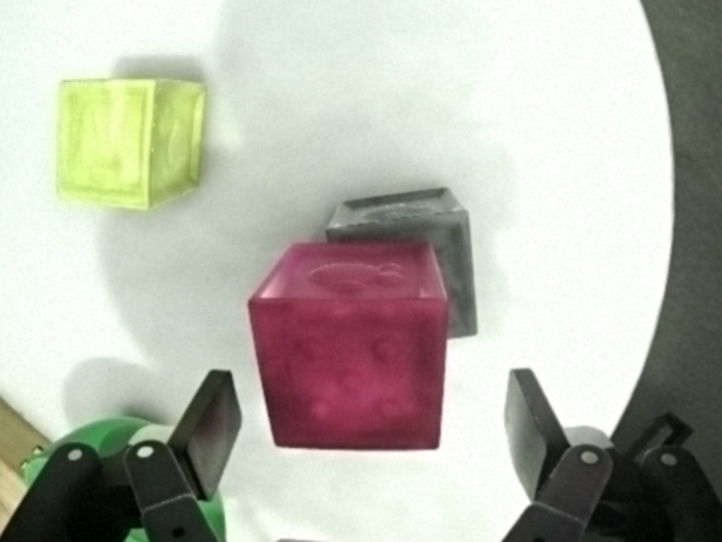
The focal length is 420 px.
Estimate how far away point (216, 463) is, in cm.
10.1
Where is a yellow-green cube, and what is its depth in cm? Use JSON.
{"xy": [112, 127], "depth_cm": 14.1}
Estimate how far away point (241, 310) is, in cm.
22.7
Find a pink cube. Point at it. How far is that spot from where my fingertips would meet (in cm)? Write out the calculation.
Where the fingertips would meet: at (373, 375), depth ≈ 13.7 cm
Pink cube: at (319, 367), depth ≈ 11.8 cm
Ahead = object depth - fingertip depth = 11.8 - 13.7 = -1.9 cm
Right of the fingertips ≈ -1.5 cm
Down from the fingertips ≈ -0.7 cm
Total distance = sqrt(ahead^2 + right^2 + down^2) = sqrt((-1.9)^2 + (-1.5)^2 + (-0.7)^2) = 2.5 cm
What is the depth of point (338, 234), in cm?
15.7
